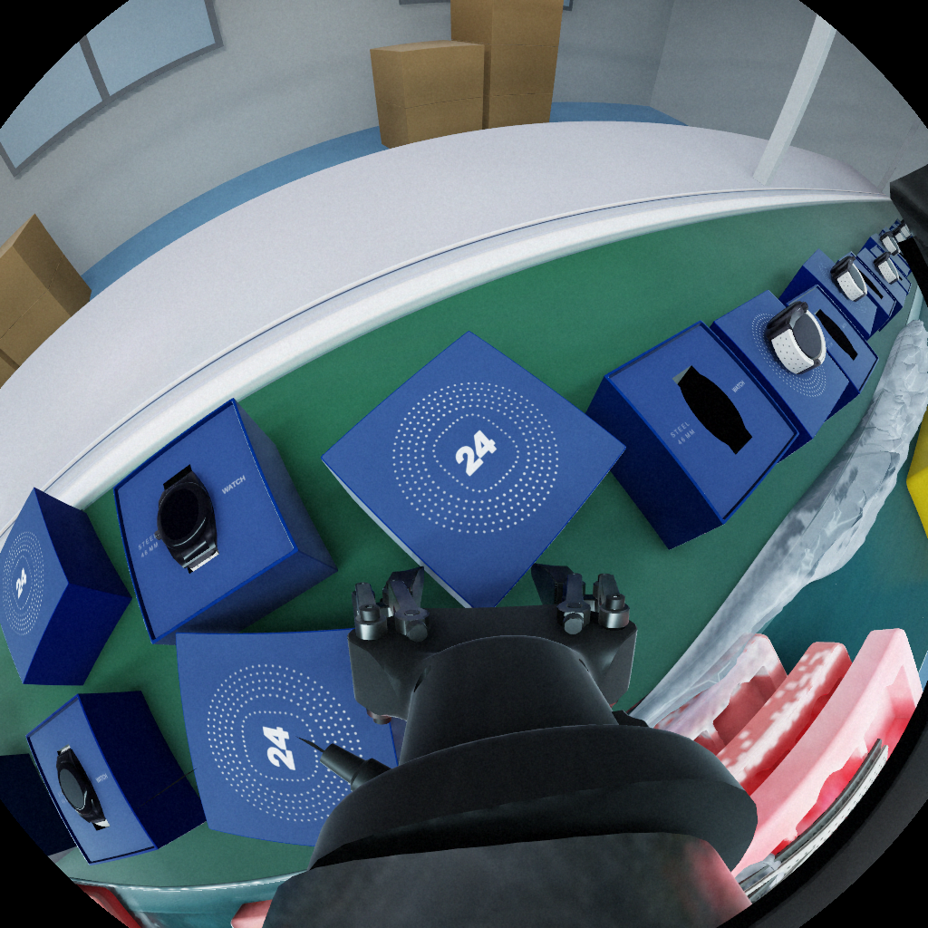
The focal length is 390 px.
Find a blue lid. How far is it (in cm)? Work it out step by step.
Pixel: (522, 452)
Opposite edges: (394, 390), (556, 536)
Size in pixels = sqrt((556 - 394)^2 + (536 - 390)^2) = 218 px
True size: about 12.4 cm
Distance from the camera = focal length * true size / size in pixels = 390 * 12.4 / 218 = 22.2 cm
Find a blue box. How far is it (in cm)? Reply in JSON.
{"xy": [114, 720], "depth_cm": 16.2}
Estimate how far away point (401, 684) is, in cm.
9.4
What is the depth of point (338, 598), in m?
0.255
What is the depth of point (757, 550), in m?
0.264
